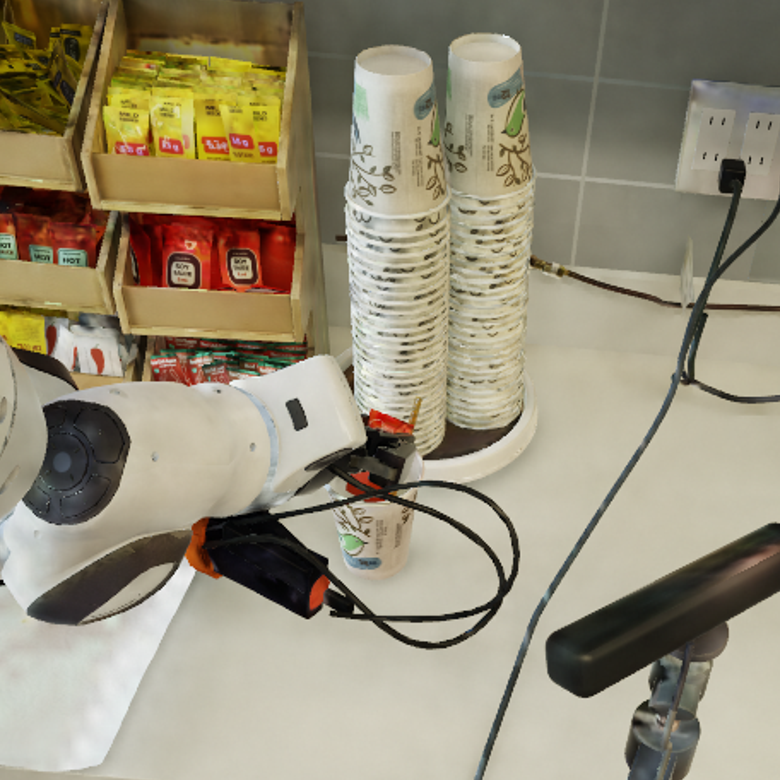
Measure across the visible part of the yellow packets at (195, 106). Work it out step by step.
Physical size ≈ 14.2 cm
Opposite edges: (108, 97), (278, 116)
Size in the image = sqrt((278 - 108)^2 + (116 - 97)^2) = 171 px
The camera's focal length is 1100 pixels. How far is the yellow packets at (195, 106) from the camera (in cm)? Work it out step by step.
Depth = focal length * physical size / size in the image = 1100 * 14.2 / 171 = 91.3 cm
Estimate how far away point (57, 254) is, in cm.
101.8
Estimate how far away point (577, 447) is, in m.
1.146
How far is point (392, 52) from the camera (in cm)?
87.2
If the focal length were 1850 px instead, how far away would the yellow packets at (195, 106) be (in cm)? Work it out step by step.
Depth = focal length * physical size / size in the image = 1850 * 14.2 / 171 = 153.6 cm
